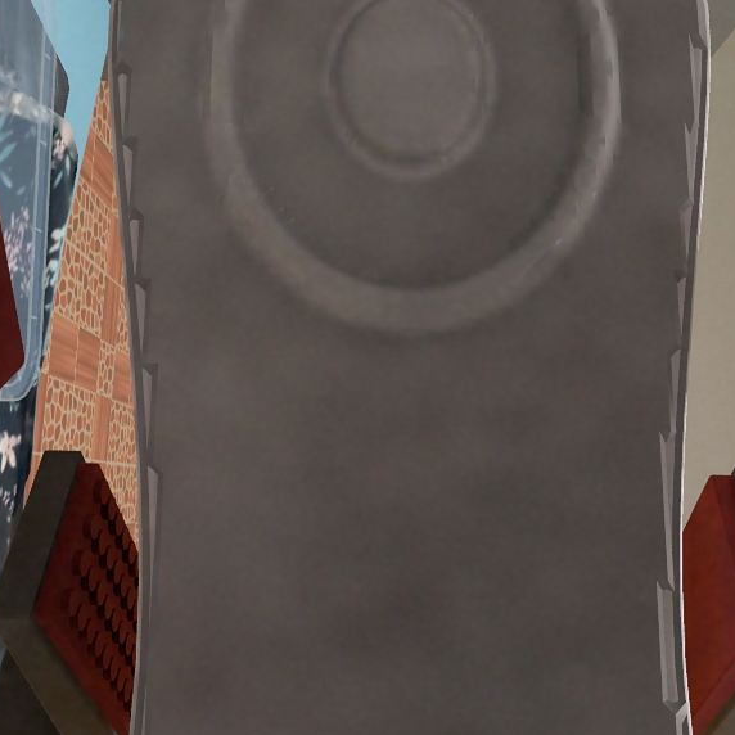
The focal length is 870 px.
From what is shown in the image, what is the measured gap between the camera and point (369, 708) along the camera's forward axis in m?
0.080

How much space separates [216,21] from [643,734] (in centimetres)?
8.3

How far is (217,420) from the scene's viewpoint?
86 mm

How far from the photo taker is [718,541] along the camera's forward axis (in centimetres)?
10.5

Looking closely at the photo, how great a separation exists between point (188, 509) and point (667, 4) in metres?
0.073

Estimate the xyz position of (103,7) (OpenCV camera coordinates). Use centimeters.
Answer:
(-42.8, -58.5, 142.5)

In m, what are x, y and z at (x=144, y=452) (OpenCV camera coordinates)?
(-0.022, 0.009, 0.087)

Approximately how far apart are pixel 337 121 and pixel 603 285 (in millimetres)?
32

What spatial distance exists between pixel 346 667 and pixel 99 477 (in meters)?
0.048

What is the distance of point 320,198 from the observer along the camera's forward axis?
90 mm

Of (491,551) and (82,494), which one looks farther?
(82,494)

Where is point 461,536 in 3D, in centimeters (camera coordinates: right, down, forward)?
(0.9, 1.6, 8.3)

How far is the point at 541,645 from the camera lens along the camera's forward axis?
81 millimetres

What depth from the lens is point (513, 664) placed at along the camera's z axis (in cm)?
8.1

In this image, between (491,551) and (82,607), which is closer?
(491,551)

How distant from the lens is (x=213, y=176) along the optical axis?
9.0 cm

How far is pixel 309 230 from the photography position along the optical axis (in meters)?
0.089

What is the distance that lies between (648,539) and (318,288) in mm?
40

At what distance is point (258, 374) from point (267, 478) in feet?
0.034

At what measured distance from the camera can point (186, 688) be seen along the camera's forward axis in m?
0.081
